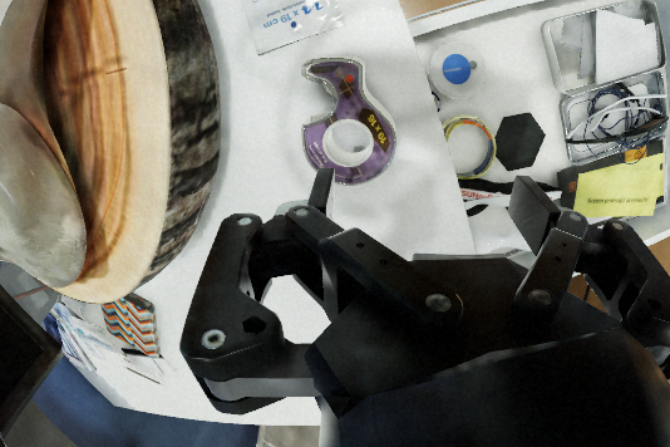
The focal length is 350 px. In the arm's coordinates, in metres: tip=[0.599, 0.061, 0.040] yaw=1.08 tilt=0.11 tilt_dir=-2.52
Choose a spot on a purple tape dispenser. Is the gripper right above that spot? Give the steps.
Purple tape dispenser: pixel (348, 167)
Where the gripper would land: (417, 143)
Error right in the image ≈ -0.041 m
Error up in the image ≈ -0.010 m
Image right, in the arm's axes = (cos(yaw), sin(yaw)) = (cos(1.08), sin(1.08)) = (0.471, 0.882)
Image up, in the arm's axes = (-sin(yaw), cos(yaw)) = (-0.882, 0.471)
Move = error right · image right + error up · image up = -0.041 · (0.471, 0.882) + (-0.010) · (-0.882, 0.471) = (-0.010, -0.041) m
Goal = tip + move = (0.599, 0.061) + (-0.010, -0.041) = (0.589, 0.020) m
Distance to move = √((-0.010)² + (-0.041)²) = 0.042 m
Lined up (within 0.02 m)? 0.042 ≥ 0.02, so no
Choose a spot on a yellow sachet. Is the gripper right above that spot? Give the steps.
Yellow sachet: pixel (641, 188)
Where the gripper would land: (417, 143)
Error right in the image ≈ 0.302 m
Error up in the image ≈ -0.067 m
Image right, in the arm's axes = (cos(yaw), sin(yaw)) = (cos(1.08), sin(1.08)) = (0.471, 0.882)
Image up, in the arm's axes = (-sin(yaw), cos(yaw)) = (-0.882, 0.471)
Move = error right · image right + error up · image up = 0.302 · (0.471, 0.882) + (-0.067) · (-0.882, 0.471) = (0.201, 0.235) m
Goal = tip + move = (0.599, 0.061) + (0.201, 0.235) = (0.800, 0.296) m
Distance to move = √(0.201² + 0.235²) = 0.309 m
Lined up (within 0.02 m)? 0.309 ≥ 0.02, so no
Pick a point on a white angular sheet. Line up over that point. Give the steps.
White angular sheet: pixel (632, 45)
Where the gripper would land: (417, 143)
Error right in the image ≈ 0.244 m
Error up in the image ≈ 0.099 m
Image right, in the arm's axes = (cos(yaw), sin(yaw)) = (cos(1.08), sin(1.08)) = (0.471, 0.882)
Image up, in the arm's axes = (-sin(yaw), cos(yaw)) = (-0.882, 0.471)
Move = error right · image right + error up · image up = 0.244 · (0.471, 0.882) + 0.099 · (-0.882, 0.471) = (0.028, 0.262) m
Goal = tip + move = (0.599, 0.061) + (0.028, 0.262) = (0.627, 0.323) m
Distance to move = √(0.028² + 0.262²) = 0.263 m
Lined up before the move (within 0.02 m)? 0.263 ≥ 0.02, so no
